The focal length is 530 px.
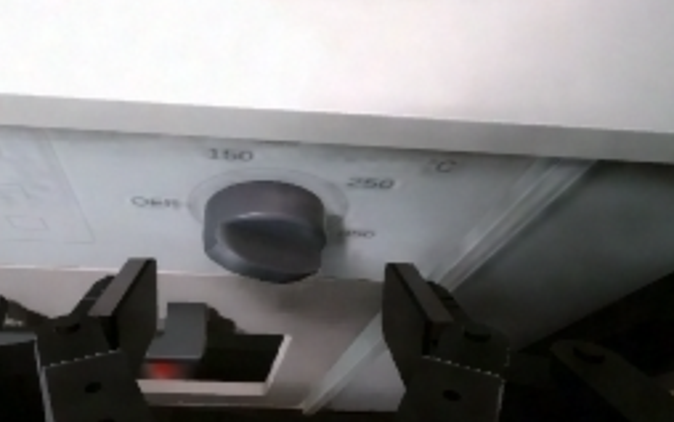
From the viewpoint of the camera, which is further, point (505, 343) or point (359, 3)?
point (359, 3)

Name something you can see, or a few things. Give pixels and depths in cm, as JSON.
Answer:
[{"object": "oven knob", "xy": [264, 234], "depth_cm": 16.2}]

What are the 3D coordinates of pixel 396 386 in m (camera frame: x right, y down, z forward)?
(0.043, 0.139, 0.461)

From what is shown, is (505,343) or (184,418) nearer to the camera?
(184,418)

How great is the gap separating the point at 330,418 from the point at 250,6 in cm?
9.4

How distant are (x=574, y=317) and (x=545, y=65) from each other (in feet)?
0.634

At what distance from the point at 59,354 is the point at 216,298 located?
0.538 feet

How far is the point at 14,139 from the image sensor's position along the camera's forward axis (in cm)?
13.2

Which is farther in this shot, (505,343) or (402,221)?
(402,221)

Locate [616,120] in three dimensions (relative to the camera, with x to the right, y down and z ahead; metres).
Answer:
(0.062, -0.021, 0.130)

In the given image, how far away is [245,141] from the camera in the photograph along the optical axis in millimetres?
140

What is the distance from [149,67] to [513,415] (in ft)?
0.331

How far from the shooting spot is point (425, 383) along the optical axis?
0.280ft

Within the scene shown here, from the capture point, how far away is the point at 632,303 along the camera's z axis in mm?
259

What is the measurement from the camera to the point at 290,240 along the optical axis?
0.545 feet

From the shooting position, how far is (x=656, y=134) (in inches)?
5.18

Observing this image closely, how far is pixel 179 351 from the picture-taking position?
24.8 cm

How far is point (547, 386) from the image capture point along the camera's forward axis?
10.7cm
